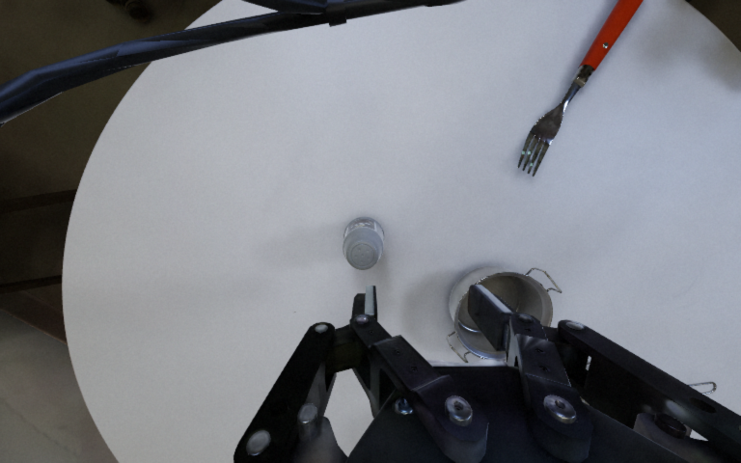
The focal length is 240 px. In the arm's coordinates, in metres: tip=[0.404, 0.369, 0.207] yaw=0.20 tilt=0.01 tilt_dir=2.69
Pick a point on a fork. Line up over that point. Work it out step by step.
Fork: at (623, 15)
Going straight down, the gripper lands at: (399, 248)
Error right in the picture: about 0.197 m
Error up in the picture: about 0.220 m
Picture right, in the arm's axes = (cos(yaw), sin(yaw)) = (cos(0.20), sin(0.20)) = (0.980, 0.199)
Picture up, in the arm's axes = (-sin(yaw), cos(yaw)) = (-0.199, 0.980)
Move = error right * picture right + error up * picture up = 0.197 * (0.980, 0.199) + 0.220 * (-0.199, 0.980) = (0.149, 0.255) m
Target = tip + move = (0.404, 0.369) + (0.149, 0.255) = (0.553, 0.624) m
Distance to move = sqrt(0.149^2 + 0.255^2) = 0.295 m
Already lined up (within 0.02 m)? 0.295 >= 0.02, so no
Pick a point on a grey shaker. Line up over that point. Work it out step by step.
Grey shaker: at (364, 237)
Going straight down, the gripper lands at: (399, 248)
Error right in the picture: about -0.038 m
Error up in the picture: about 0.029 m
Picture right, in the arm's axes = (cos(yaw), sin(yaw)) = (cos(0.20), sin(0.20)) = (0.980, 0.199)
Picture up, in the arm's axes = (-sin(yaw), cos(yaw)) = (-0.199, 0.980)
Move = error right * picture right + error up * picture up = -0.038 * (0.980, 0.199) + 0.029 * (-0.199, 0.980) = (-0.043, 0.021) m
Target = tip + move = (0.404, 0.369) + (-0.043, 0.021) = (0.361, 0.390) m
Distance to move = sqrt((-0.043)^2 + 0.021^2) = 0.048 m
Already lined up (within 0.02 m)? 0.048 >= 0.02, so no
